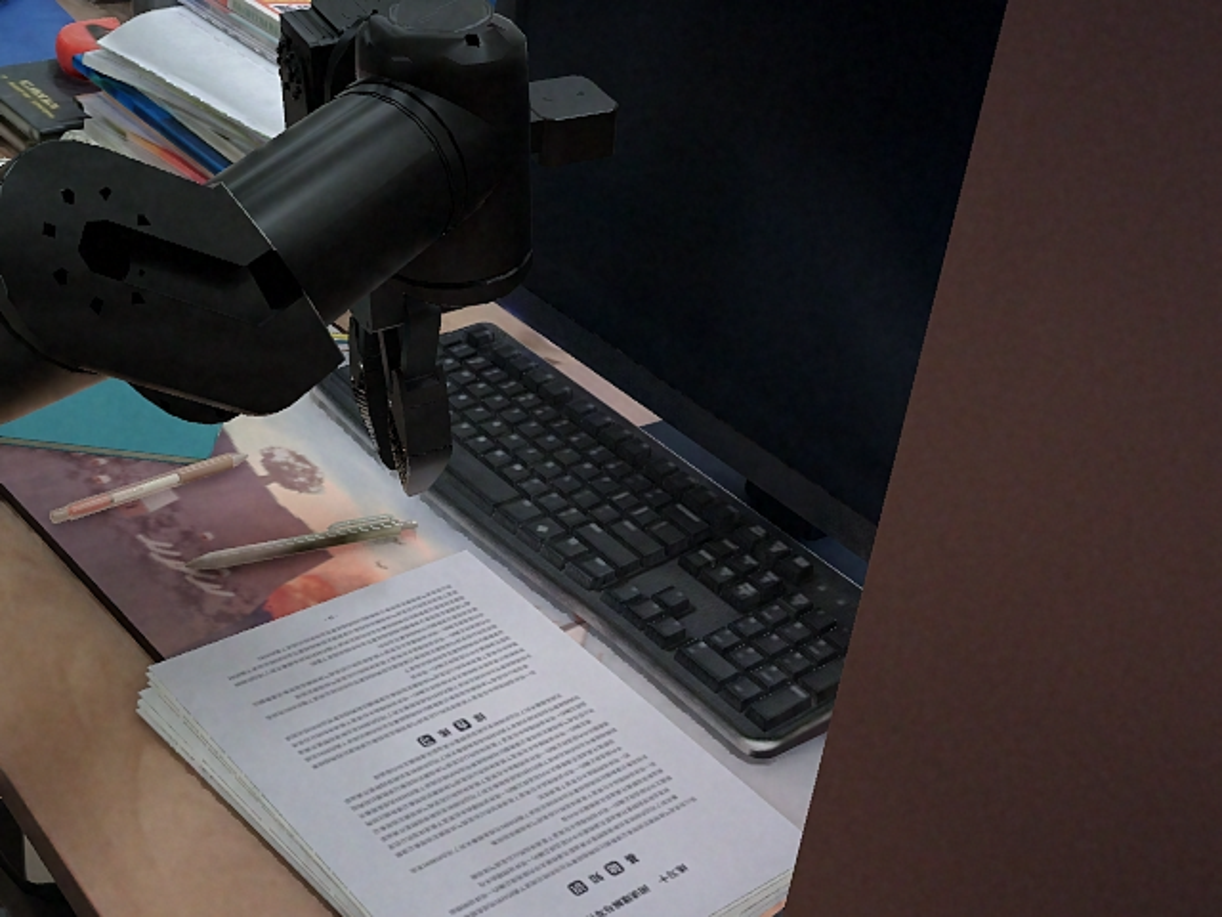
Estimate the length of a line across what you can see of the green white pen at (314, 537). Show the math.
True size: about 14.2 cm
Endpoints: (187, 562), (415, 519)
Size in the image = sqrt((415 - 187)^2 + (562 - 519)^2) = 232 px
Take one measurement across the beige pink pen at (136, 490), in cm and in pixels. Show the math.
True size: about 13.4 cm
Endpoints: (49, 518), (247, 455)
Size in the image = sqrt((247 - 49)^2 + (518 - 455)^2) = 208 px
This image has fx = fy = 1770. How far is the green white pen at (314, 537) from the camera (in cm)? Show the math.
Depth = focal length * true size / size in the image = 1770 * 14.2 / 232 = 108.3 cm
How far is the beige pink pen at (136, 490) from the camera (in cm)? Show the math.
Depth = focal length * true size / size in the image = 1770 * 13.4 / 208 = 114.0 cm
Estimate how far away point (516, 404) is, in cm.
119.6
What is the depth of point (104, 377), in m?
0.584
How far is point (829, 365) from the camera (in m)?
1.016
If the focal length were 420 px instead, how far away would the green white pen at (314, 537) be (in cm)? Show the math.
Depth = focal length * true size / size in the image = 420 * 14.2 / 232 = 25.7 cm
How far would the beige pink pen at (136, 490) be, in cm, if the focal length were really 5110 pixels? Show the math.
Depth = focal length * true size / size in the image = 5110 * 13.4 / 208 = 329.2 cm
